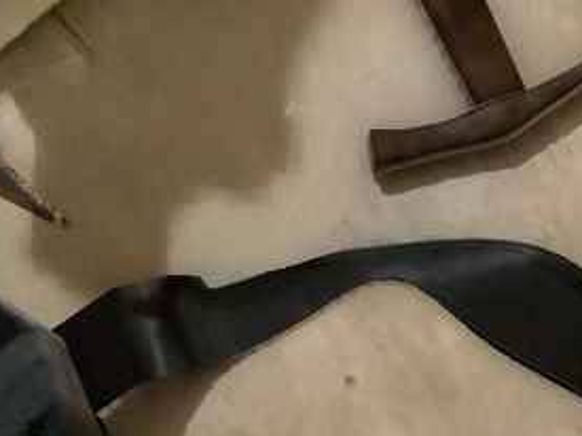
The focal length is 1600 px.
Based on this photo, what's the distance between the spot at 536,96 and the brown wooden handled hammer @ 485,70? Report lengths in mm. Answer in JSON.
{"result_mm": 28}
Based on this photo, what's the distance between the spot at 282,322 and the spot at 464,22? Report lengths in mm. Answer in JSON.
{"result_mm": 178}
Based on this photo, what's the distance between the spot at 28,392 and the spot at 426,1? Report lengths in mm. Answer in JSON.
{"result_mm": 314}
